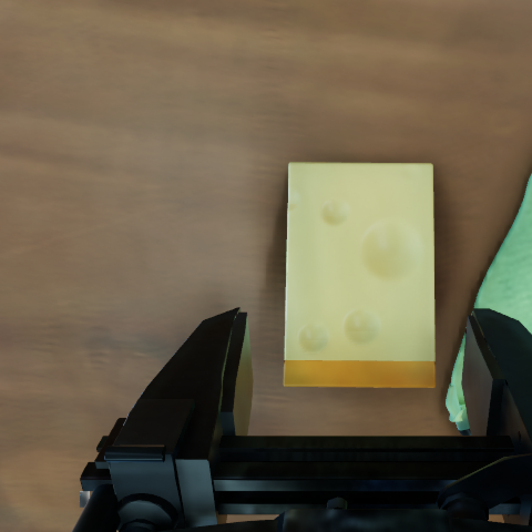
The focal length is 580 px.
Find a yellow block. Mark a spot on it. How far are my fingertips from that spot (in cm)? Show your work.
Where the fingertips would meet: at (358, 344), depth: about 14.6 cm
Yellow block: at (385, 338), depth: about 14.0 cm
Forward = object depth - fingertip depth = 14.0 - 14.6 = -0.6 cm
Right of the fingertips: about 0.6 cm
Down from the fingertips: about -0.2 cm
Total distance = sqrt(forward^2 + right^2 + down^2) = sqrt((-0.6)^2 + 0.6^2 + (-0.2)^2) = 0.9 cm
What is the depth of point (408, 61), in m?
0.14
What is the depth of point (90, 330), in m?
0.17
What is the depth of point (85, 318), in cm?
16.9
